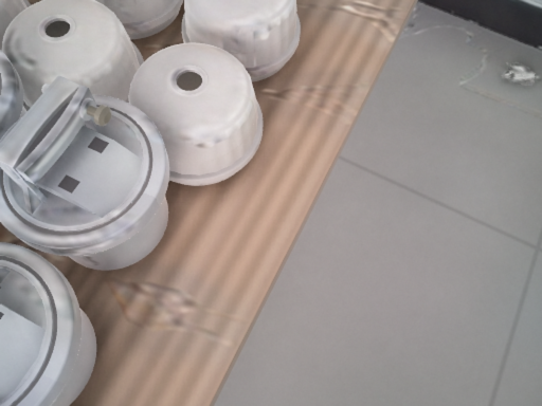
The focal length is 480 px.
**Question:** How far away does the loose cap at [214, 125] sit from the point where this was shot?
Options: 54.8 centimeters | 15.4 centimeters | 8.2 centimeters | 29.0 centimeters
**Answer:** 15.4 centimeters

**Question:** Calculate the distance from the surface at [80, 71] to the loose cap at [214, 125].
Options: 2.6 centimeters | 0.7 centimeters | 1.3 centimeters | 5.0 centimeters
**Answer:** 5.0 centimeters

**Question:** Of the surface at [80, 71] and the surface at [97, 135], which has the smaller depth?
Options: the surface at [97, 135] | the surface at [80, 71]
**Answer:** the surface at [97, 135]

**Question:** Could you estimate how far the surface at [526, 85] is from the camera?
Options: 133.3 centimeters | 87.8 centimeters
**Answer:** 87.8 centimeters

